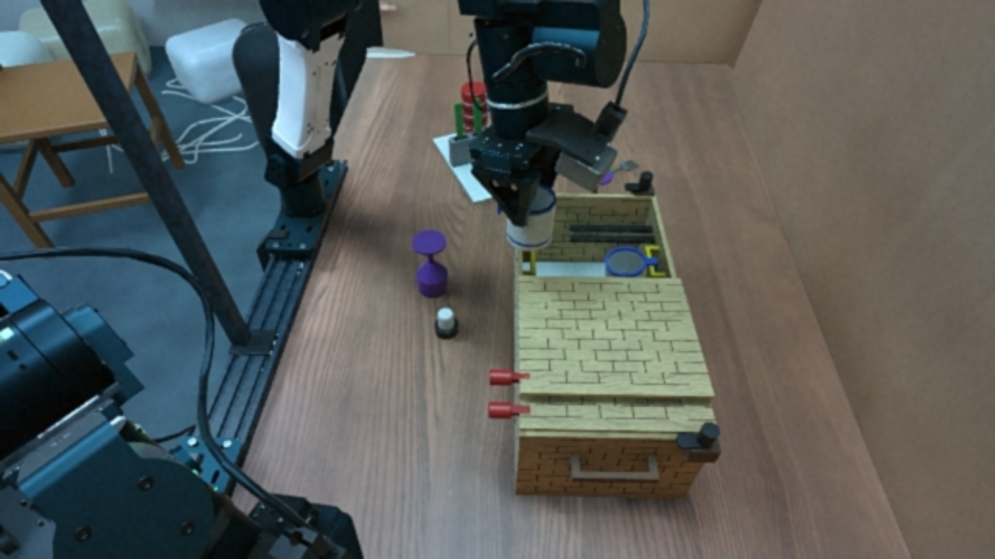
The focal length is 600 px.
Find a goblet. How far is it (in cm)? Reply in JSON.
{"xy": [428, 288], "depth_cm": 85.1}
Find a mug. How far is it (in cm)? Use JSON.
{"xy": [544, 225], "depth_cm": 63.5}
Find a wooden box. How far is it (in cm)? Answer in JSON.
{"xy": [590, 412], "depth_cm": 58.4}
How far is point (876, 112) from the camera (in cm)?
76.8
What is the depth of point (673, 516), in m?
0.658
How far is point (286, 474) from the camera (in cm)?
68.6
